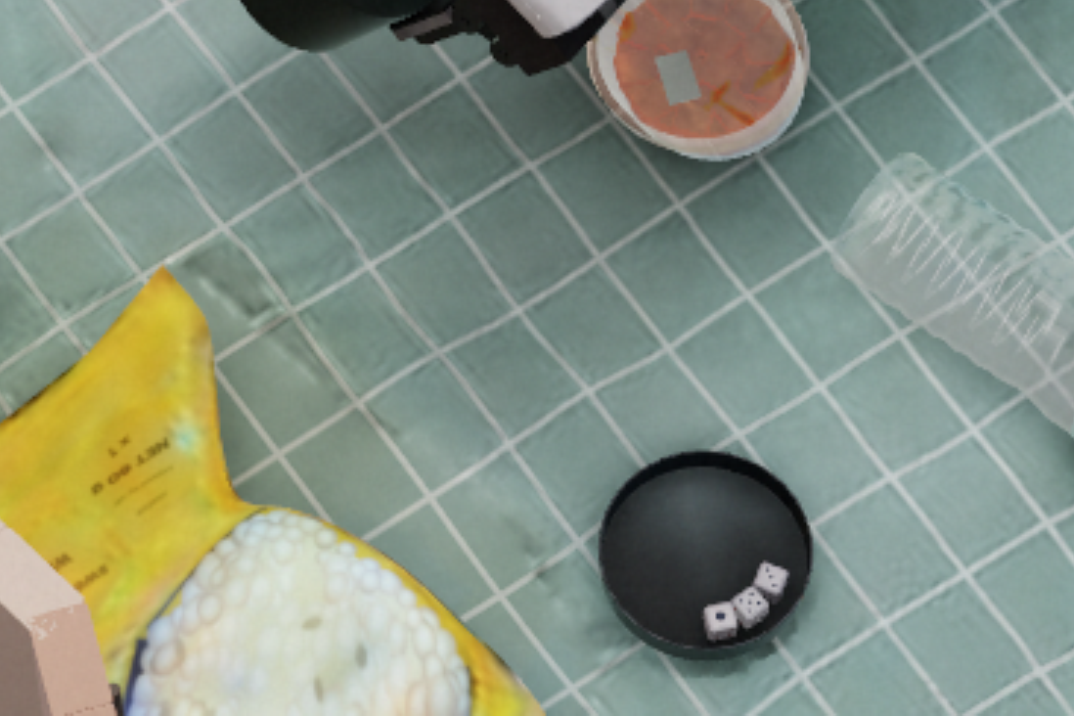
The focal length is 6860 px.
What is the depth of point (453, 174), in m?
2.732
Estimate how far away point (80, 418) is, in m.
2.641
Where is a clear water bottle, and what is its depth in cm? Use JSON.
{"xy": [952, 289], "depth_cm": 265.8}
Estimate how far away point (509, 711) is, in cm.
259.7
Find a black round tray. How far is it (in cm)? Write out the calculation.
Pixel: (714, 547)
Edge pixels: (599, 554), (812, 554)
Span in pixels = 812 - 599 = 213 px
Actual span ≈ 8.3 cm
Distance = focal length × actual span / span in pixels = 6860 × 8.3 / 213 = 267.3 cm
